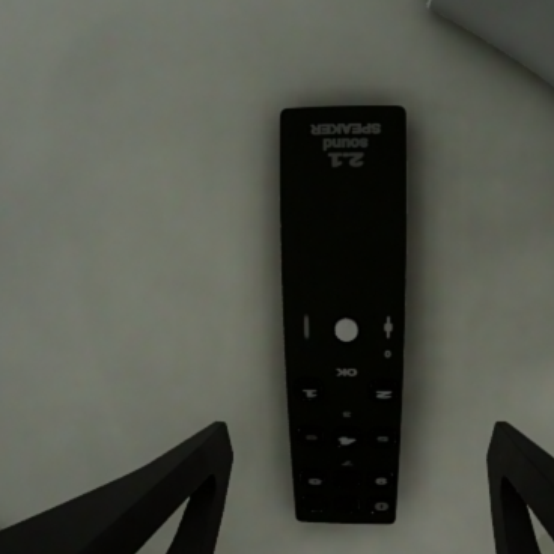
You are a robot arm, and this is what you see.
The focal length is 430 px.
<question>For this image, is the camera closer to pixel <184, 447> or not, when compared with pixel <360, 178>?</question>
<answer>yes</answer>
<question>Distance of the black remote @ <336, 438> from the lens? Report lengths in cm. Roughly is fine. Just the number.</question>
<answer>14</answer>
<question>What's the camera's distance to pixel <170, 476>? Report lengths in cm. Roughly is fine. Just the number.</question>
<answer>8</answer>
<question>Please report the distance between the lens and pixel <521, 438>. Report lengths in cm. Roughly is fine. Just the number.</question>
<answer>8</answer>
